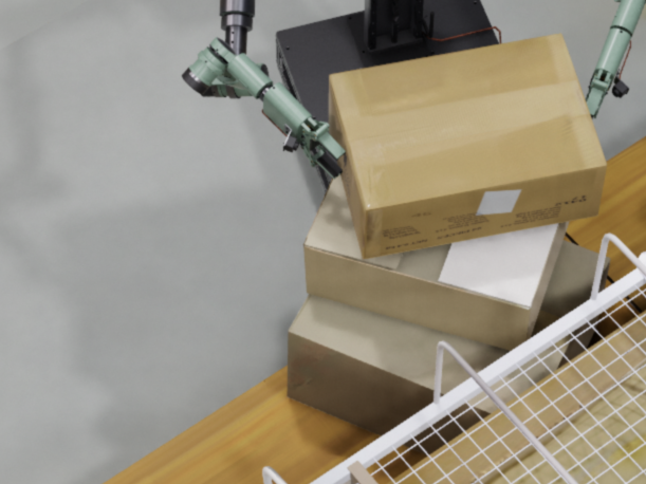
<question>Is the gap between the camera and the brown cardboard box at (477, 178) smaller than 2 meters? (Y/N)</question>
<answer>N</answer>
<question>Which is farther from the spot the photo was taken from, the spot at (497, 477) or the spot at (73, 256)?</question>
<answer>the spot at (73, 256)</answer>
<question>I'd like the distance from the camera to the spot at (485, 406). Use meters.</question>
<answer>4.56 meters</answer>
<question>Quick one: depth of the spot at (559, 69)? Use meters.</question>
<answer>4.52 meters</answer>
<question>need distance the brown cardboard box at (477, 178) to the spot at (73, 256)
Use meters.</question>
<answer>1.90 meters</answer>
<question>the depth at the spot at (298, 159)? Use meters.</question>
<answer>6.21 meters</answer>
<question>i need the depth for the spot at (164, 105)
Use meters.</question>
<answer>6.31 meters</answer>
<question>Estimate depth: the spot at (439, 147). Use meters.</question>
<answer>4.43 meters</answer>
